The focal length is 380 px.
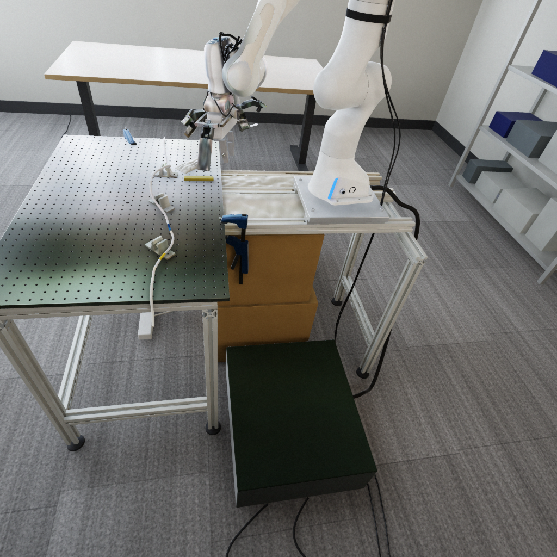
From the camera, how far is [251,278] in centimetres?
141.4

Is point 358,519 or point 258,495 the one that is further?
point 358,519

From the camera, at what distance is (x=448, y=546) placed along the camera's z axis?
131.6 centimetres

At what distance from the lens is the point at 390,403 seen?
5.553 feet

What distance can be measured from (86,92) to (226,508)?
2.654 meters

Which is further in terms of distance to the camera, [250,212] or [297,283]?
[297,283]

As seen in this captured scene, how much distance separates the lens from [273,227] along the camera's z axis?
1243mm

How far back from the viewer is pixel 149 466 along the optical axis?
1398 millimetres

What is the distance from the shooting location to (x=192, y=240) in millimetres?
1115

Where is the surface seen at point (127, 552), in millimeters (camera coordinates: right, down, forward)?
(-486, 880, 1207)

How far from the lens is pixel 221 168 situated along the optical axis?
306.2 cm

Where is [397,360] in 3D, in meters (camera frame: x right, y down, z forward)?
(0.592, 0.406, 1.868)

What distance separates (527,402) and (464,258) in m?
1.049

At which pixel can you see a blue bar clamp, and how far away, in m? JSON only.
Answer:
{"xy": [239, 247], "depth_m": 1.253}

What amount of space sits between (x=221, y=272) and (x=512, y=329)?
184.1 cm

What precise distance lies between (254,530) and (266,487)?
20.3 centimetres

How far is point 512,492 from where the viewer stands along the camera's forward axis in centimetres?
147.0

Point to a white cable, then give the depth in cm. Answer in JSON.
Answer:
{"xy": [168, 249], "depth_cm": 104.6}

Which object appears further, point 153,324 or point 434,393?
point 434,393
